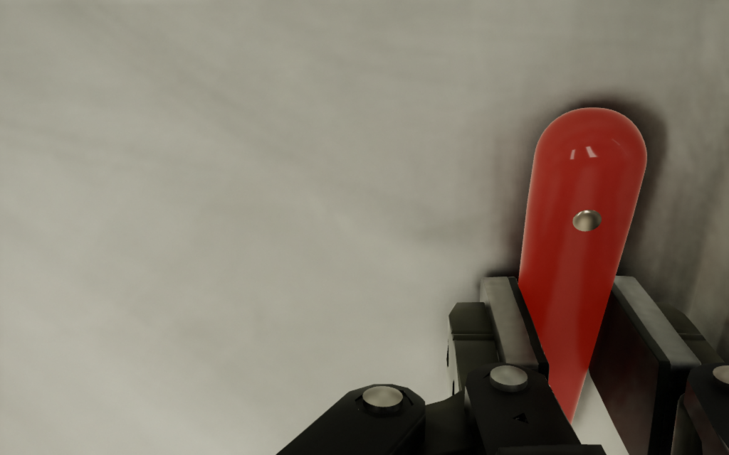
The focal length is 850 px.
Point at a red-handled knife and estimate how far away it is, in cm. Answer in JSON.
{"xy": [585, 194], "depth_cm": 13.4}
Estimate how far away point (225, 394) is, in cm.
18.7
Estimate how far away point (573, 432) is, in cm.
10.9
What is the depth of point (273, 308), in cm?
17.0
